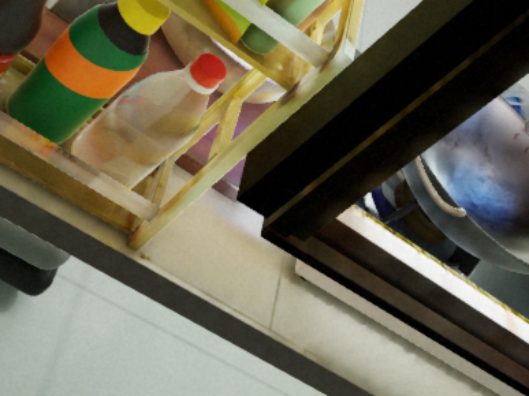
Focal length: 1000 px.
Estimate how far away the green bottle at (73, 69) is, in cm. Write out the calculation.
True size ≈ 7.8 cm
Edge pixels: (50, 46), (106, 102)
Apparent size = √((106 − 50)² + (102 − 46)²) = 79 px
Distance = focal length × true size ÷ apparent size = 1000 × 7.8 ÷ 79 = 98.7 cm
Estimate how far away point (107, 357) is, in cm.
194.4
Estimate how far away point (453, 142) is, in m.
1.39
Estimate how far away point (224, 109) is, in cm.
109.4
